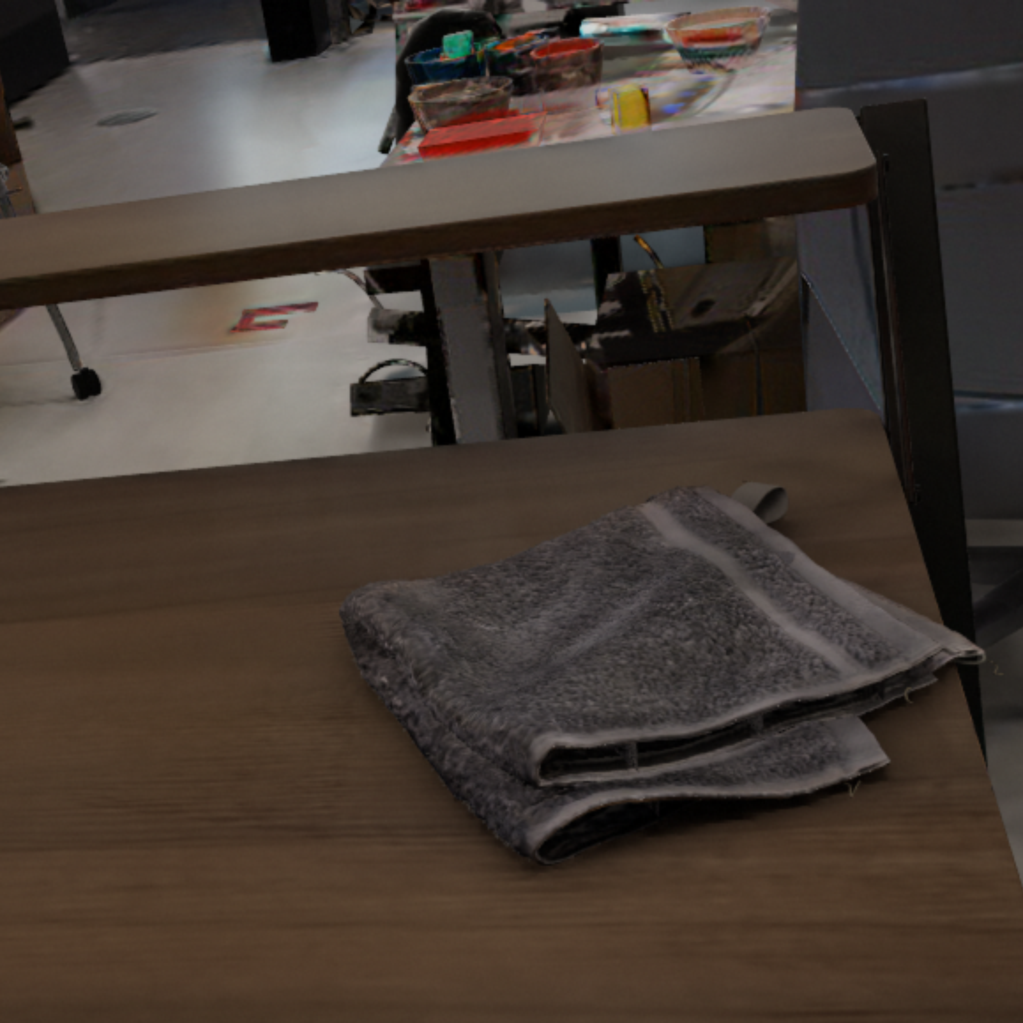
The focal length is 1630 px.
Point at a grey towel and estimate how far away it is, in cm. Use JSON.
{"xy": [693, 668], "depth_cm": 56.1}
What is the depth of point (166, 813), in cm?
58.2
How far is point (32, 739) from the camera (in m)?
0.65
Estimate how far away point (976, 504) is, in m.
1.47
